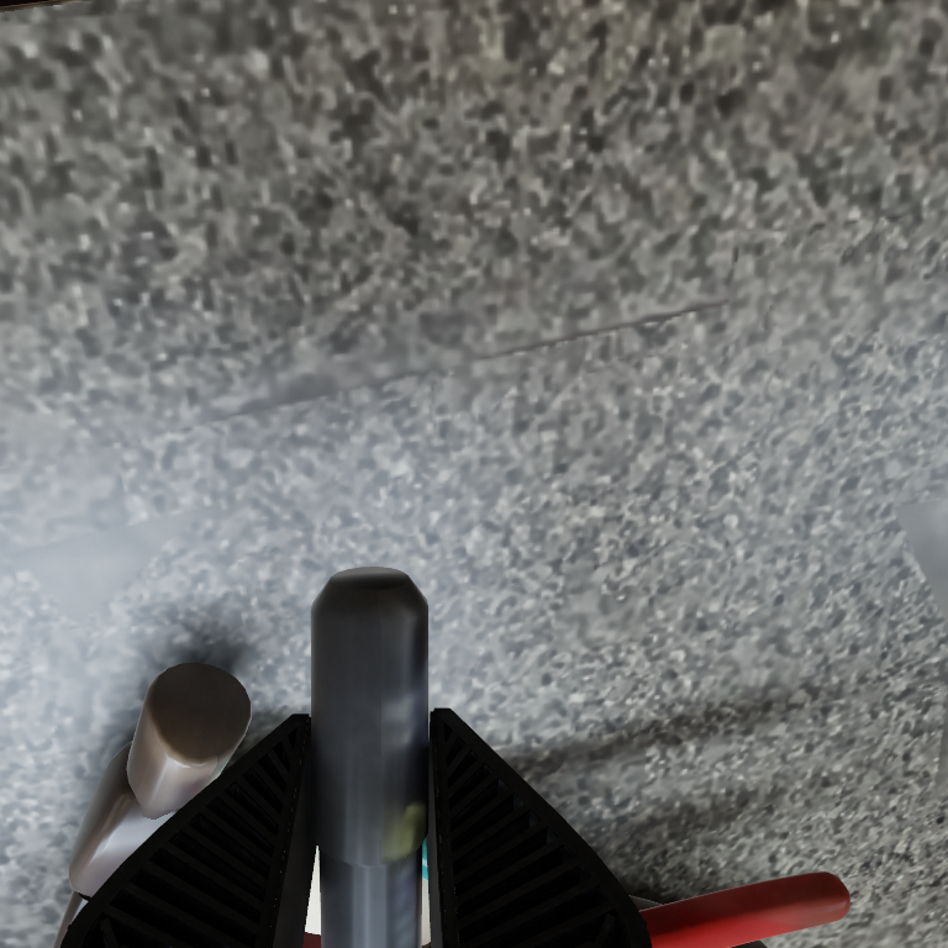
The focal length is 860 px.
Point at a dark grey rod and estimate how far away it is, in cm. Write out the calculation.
Pixel: (347, 693)
Endpoints: (311, 757), (428, 757)
Size in pixels = 428 - 311 = 117 px
True size ≈ 1.8 cm
Distance from the camera = focal length · true size / size in pixels = 860 · 1.8 / 117 = 13.2 cm
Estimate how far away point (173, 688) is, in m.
0.200
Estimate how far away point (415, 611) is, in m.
0.126
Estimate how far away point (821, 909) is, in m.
0.225
